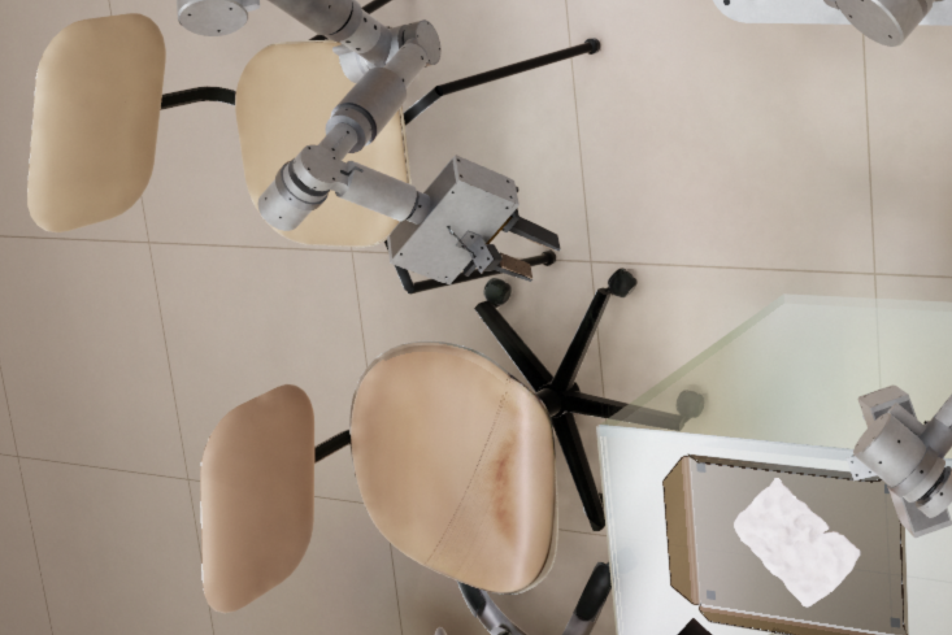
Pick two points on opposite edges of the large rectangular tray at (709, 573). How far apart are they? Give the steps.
Physical size: about 35.3 cm
Edges: (666, 539), (906, 565)
Size in pixels = sqrt((906 - 666)^2 + (565 - 539)^2) = 241 px
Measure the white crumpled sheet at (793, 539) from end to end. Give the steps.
Physical size: about 16.6 cm
Edges: (753, 499), (838, 585)
Size in pixels = sqrt((838 - 753)^2 + (585 - 499)^2) = 121 px
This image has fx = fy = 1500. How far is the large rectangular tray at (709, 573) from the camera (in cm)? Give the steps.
Depth = focal length * physical size / size in pixels = 1500 * 35.3 / 241 = 219.7 cm
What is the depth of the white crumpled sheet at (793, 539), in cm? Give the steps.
Depth = focal length * physical size / size in pixels = 1500 * 16.6 / 121 = 205.8 cm
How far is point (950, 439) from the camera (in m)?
1.44
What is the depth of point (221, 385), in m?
3.58
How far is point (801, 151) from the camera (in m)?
2.76
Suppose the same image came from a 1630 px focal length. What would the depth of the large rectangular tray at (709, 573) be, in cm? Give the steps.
Depth = focal length * physical size / size in pixels = 1630 * 35.3 / 241 = 238.8 cm
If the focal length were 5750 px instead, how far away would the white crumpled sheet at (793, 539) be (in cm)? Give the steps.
Depth = focal length * physical size / size in pixels = 5750 * 16.6 / 121 = 788.8 cm
